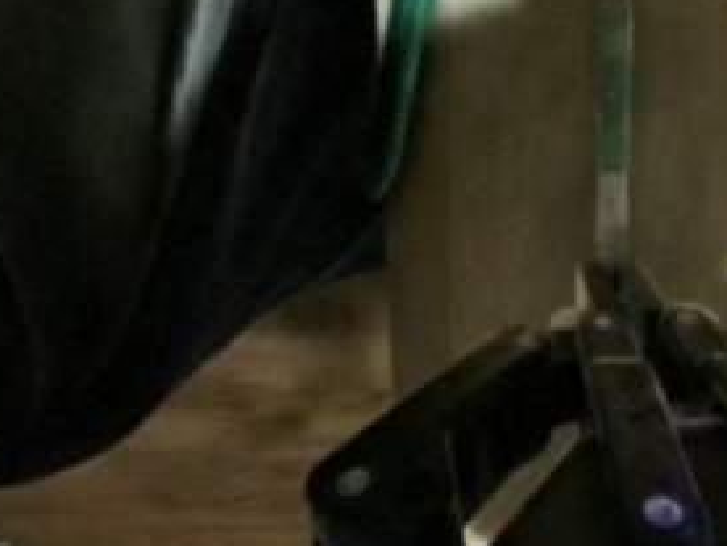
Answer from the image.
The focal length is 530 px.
> Of point (644, 457) and point (93, 396), which has the smaller depth?
point (644, 457)
> Tell me the distance from the viewpoint to point (412, 370). Measure in cm.
22.3 centimeters
> Is point (607, 370) more remote from the camera than the green pen at (370, 154)? Return a boolean.
false
> how far away is point (659, 130) from the camera in this shot
Measure in cm.
15.7 centimeters
